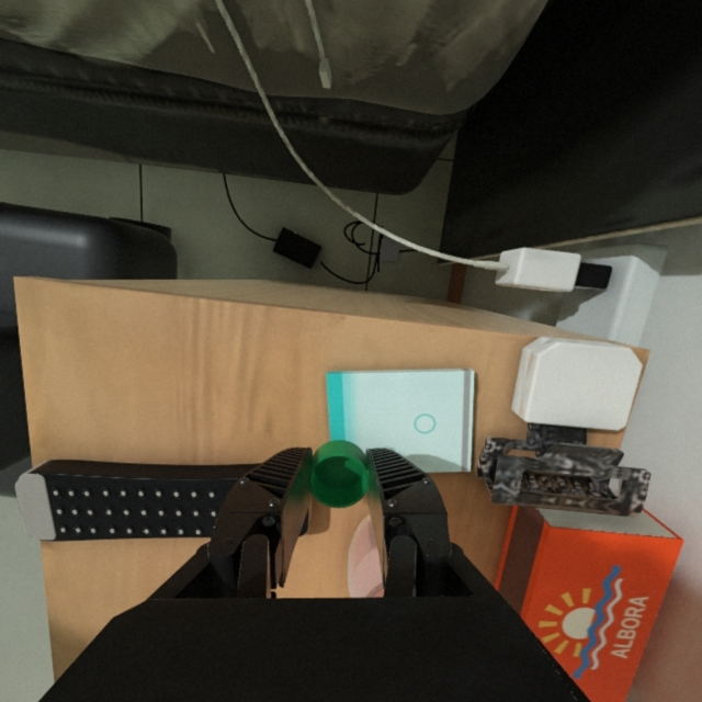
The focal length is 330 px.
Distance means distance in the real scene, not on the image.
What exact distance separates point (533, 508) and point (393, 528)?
13.6cm

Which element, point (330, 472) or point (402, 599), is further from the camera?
point (330, 472)

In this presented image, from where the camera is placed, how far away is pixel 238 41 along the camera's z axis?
20.7 cm

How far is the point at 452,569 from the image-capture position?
0.297 feet

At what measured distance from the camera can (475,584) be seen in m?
0.09

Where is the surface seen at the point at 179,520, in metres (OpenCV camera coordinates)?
(-0.109, 0.108, 0.210)

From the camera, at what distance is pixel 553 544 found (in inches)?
7.33

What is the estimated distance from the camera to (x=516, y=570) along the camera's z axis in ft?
0.70

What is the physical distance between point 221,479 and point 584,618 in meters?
0.23

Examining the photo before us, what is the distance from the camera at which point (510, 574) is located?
8.59 inches

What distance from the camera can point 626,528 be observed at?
0.19 meters

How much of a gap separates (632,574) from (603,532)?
3.5 cm

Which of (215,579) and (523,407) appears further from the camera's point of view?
(523,407)

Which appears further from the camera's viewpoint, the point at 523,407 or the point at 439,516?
the point at 523,407

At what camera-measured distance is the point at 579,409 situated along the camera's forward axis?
0.19m

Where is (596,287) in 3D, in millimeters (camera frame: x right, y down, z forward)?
(187, -48, 251)

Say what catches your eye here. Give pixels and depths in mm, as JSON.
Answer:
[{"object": "small white case", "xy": [599, 378], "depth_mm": 185}, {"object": "white cable", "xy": [321, 187], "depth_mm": 291}, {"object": "green bottle cap", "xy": [343, 477], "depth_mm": 176}, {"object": "black tv remote", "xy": [63, 509], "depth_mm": 208}, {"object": "black marbled hair clip", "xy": [565, 468], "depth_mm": 187}, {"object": "white charger", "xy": [545, 276], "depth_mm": 245}]

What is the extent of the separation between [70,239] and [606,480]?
636 mm
